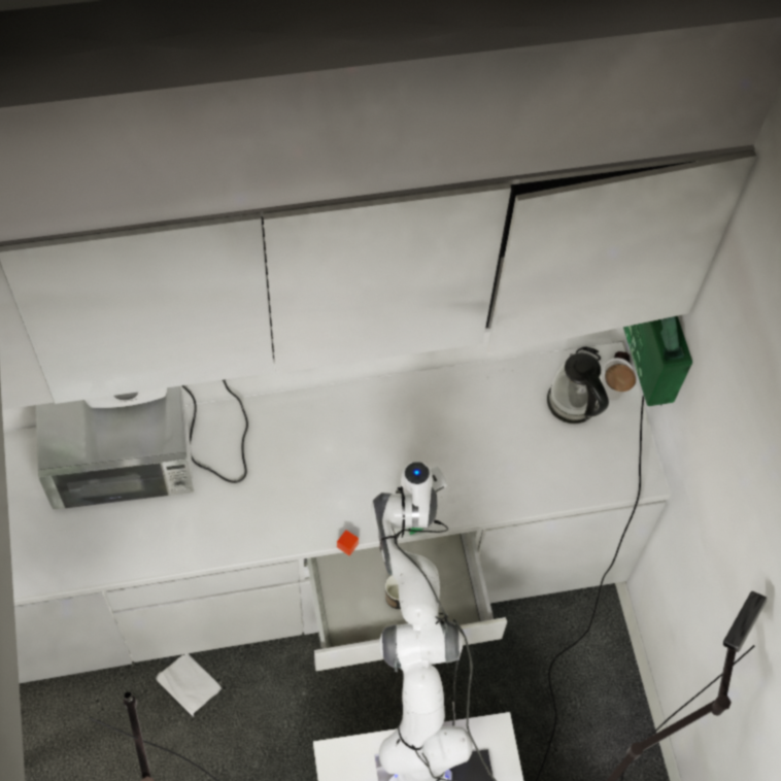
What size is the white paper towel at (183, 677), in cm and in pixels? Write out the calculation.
True size: about 19.3 cm
Opposite edges: (170, 664), (207, 701)
Size in the image = sqrt((207 - 170)^2 + (701 - 664)^2) = 52 px
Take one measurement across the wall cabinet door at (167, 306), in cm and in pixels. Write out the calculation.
True size: about 59.6 cm
Opposite edges: (24, 325), (267, 294)
Size in the image = sqrt((267 - 24)^2 + (325 - 294)^2) = 245 px
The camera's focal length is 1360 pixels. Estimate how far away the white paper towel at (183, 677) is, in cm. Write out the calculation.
Distance = focal length * true size / size in the image = 1360 * 19.3 / 52 = 504.8 cm
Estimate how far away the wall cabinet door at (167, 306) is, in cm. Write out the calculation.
Distance = focal length * true size / size in the image = 1360 * 59.6 / 245 = 330.8 cm
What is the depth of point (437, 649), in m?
3.57
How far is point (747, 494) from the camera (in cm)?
369.4
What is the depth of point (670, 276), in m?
3.71
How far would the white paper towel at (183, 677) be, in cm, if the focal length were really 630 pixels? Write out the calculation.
Distance = focal length * true size / size in the image = 630 * 19.3 / 52 = 233.8 cm
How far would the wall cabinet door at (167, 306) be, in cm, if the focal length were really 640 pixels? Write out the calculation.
Distance = focal length * true size / size in the image = 640 * 59.6 / 245 = 155.7 cm
